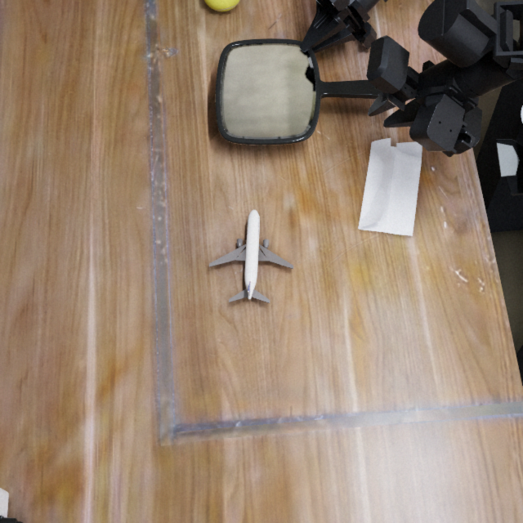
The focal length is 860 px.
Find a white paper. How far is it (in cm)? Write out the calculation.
Location: (385, 163)
Opposite edges: (365, 182), (418, 190)
Span in the image = √((418 - 365)² + (190 - 182)²) = 54 px
Physical span ≈ 7.7 cm
Distance from the camera = focal length · physical span / span in the image = 860 · 7.7 / 54 = 122.6 cm
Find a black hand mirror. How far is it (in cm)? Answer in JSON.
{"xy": [273, 113], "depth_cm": 124.9}
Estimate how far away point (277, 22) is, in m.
1.398
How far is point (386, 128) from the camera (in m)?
1.301
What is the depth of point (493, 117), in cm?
195.8
